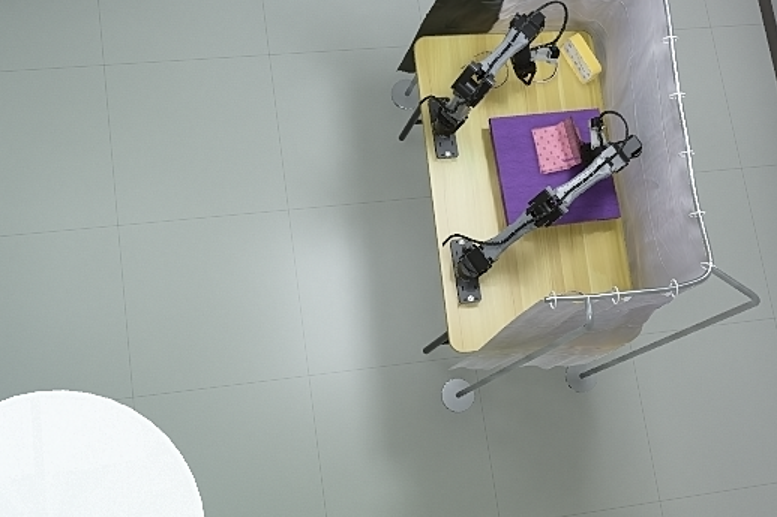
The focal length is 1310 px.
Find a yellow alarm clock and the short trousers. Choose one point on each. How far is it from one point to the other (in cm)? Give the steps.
Yellow alarm clock: pixel (576, 60), depth ≈ 427.5 cm
Short trousers: pixel (552, 140), depth ≈ 409.6 cm
Difference across the image ≈ 27.8 cm
Depth difference = 427.5 - 409.6 = 17.9 cm
Distance = sqrt(difference across the image^2 + depth difference^2) = sqrt(27.8^2 + 17.9^2) = 33.1 cm
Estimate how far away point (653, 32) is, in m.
3.719
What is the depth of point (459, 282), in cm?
398.6
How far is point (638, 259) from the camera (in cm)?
401.9
